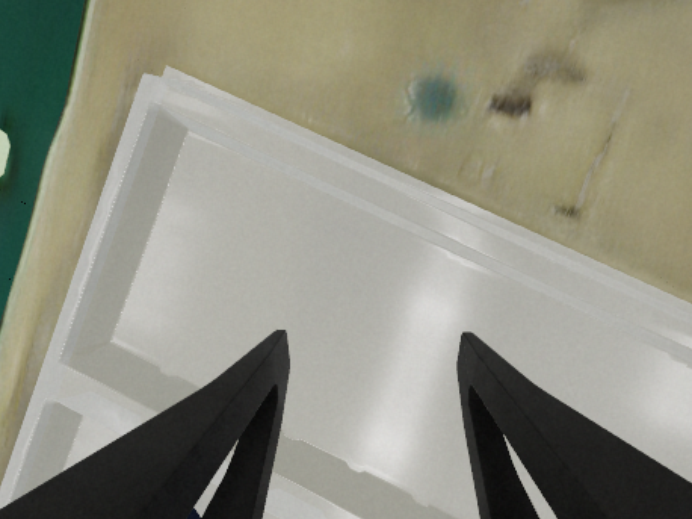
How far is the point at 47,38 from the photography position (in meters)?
0.21

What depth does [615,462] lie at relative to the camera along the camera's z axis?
0.05 metres

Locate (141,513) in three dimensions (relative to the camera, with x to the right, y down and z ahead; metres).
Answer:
(-0.023, 0.030, 0.050)

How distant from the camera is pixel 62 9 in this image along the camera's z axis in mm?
204

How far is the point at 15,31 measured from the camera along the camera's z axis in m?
0.21

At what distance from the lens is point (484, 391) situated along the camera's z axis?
8.8cm

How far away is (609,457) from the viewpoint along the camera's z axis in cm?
5.4

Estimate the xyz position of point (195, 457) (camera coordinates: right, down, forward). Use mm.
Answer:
(-21, 29, 63)

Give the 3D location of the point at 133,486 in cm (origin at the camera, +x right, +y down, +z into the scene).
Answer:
(-2.6, 2.9, 5.4)

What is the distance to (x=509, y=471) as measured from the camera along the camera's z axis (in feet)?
0.29

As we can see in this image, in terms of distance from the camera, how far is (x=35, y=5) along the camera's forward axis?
20.7 cm

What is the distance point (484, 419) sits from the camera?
9.7 centimetres
